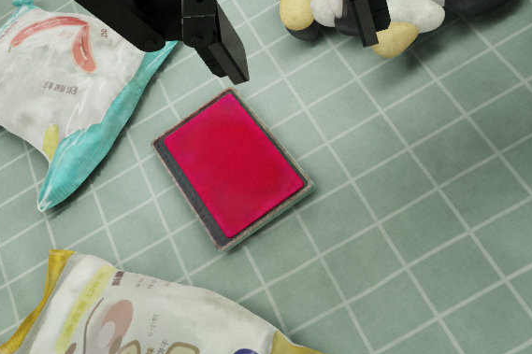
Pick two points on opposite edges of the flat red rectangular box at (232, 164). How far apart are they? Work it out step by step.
True size ~ 8.5 cm
Endpoints: (184, 198), (275, 135)
Size in pixels = sqrt((275 - 184)**2 + (198 - 135)**2) = 111 px
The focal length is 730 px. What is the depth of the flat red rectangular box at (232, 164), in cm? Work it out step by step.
Distance = focal length * true size / size in pixels = 730 * 8.5 / 111 = 55.9 cm
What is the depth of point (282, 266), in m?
0.52
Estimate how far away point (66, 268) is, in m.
0.55
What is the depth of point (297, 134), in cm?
56.8
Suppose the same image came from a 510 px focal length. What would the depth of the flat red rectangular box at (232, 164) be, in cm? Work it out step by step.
Distance = focal length * true size / size in pixels = 510 * 8.5 / 111 = 39.1 cm
